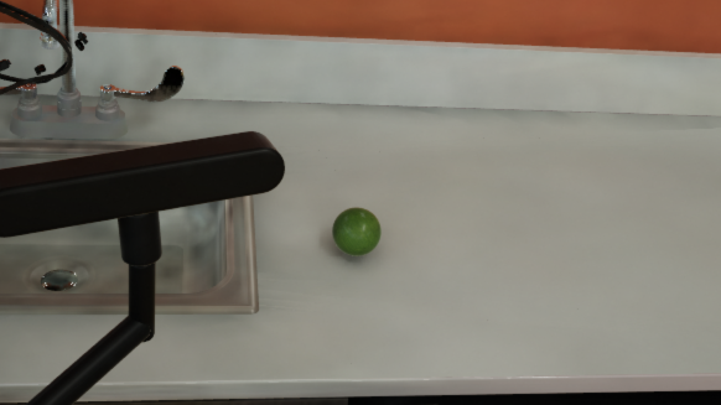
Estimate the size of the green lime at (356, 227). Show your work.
Actual span ≈ 6.0 cm
Edges: (356, 206), (356, 256)
Span in pixels = 256 - 206 = 50 px
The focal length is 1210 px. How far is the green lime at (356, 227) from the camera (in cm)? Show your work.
Depth = focal length · actual span / span in pixels = 1210 · 6.0 / 50 = 145.2 cm
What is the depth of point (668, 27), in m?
1.851
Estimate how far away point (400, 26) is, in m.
1.776
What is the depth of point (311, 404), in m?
1.299
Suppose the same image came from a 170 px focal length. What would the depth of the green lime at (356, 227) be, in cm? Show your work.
Depth = focal length · actual span / span in pixels = 170 · 6.0 / 50 = 20.4 cm
